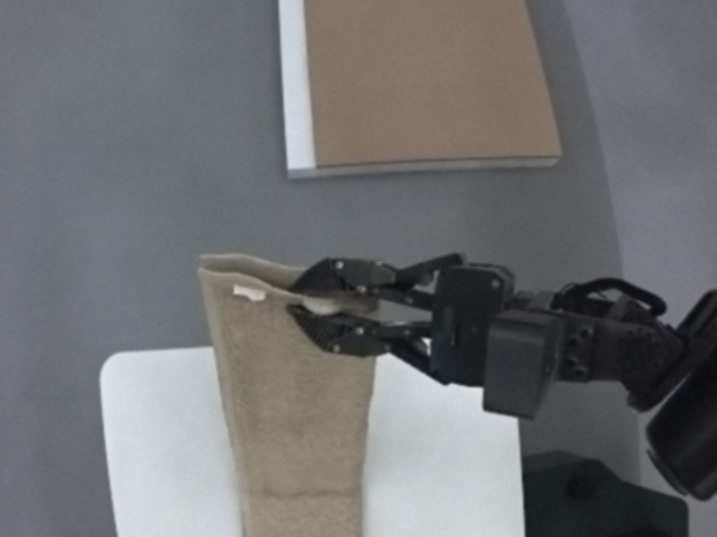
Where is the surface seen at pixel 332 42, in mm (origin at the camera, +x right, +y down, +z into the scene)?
(-84, -702, 1593)

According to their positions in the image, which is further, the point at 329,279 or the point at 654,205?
the point at 654,205

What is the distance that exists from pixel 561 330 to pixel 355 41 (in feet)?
4.963

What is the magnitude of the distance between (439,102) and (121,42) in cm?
108.6

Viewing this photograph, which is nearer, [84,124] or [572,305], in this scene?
[572,305]

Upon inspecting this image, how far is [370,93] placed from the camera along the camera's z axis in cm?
157.2

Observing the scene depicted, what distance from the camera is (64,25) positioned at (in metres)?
1.631

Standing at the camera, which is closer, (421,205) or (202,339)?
(202,339)

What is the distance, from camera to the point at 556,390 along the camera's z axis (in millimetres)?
1569

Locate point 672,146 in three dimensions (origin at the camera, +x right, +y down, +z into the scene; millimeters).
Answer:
(1179, -476, 1787)

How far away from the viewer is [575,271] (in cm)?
164.6

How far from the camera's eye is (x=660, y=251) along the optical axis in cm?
169.7

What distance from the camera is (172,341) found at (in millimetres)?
1482

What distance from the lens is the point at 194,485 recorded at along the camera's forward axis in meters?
0.691

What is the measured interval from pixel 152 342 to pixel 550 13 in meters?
1.806

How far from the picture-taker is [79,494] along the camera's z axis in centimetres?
136.7

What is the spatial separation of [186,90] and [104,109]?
27.9cm

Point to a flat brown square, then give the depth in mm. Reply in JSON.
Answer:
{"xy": [426, 34], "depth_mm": 1633}
